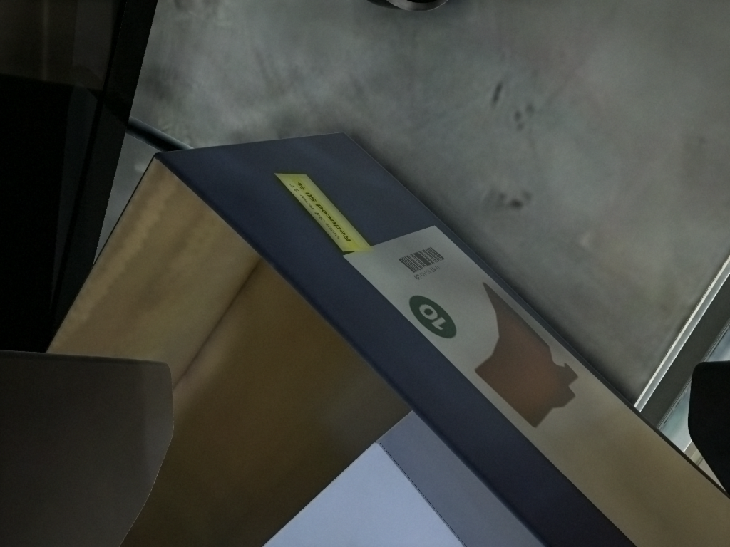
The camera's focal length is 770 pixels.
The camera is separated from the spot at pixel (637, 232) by 11.3 inches.
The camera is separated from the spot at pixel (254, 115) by 14.7 inches.
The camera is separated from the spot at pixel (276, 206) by 9.9 inches.
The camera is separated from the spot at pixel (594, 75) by 11.2 inches.
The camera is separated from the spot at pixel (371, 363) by 8.4 inches.
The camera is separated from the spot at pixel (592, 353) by 12.0 inches.
